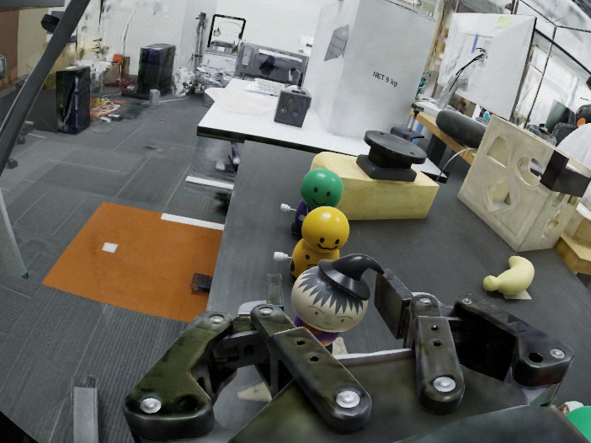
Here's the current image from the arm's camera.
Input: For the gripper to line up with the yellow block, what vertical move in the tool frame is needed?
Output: 0.045 metres up
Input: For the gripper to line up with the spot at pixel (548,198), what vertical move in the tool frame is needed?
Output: 0.029 metres up
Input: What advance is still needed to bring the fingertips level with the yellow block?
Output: approximately 0.142 metres
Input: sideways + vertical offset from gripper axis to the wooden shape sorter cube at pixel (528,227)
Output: 0.295 metres right, 0.012 metres down
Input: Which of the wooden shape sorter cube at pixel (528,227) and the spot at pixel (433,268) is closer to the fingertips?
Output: the spot at pixel (433,268)
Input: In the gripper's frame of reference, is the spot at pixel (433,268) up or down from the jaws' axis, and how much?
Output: 0.033 metres down
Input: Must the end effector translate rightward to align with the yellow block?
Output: yes
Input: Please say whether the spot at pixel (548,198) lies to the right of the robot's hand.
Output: yes
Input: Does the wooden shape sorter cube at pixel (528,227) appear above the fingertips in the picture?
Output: yes
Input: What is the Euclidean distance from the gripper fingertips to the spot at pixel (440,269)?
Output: approximately 0.165 metres
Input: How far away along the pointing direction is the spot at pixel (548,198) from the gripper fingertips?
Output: approximately 0.127 metres
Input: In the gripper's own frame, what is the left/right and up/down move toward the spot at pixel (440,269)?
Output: 0.129 metres right, 0.035 metres down
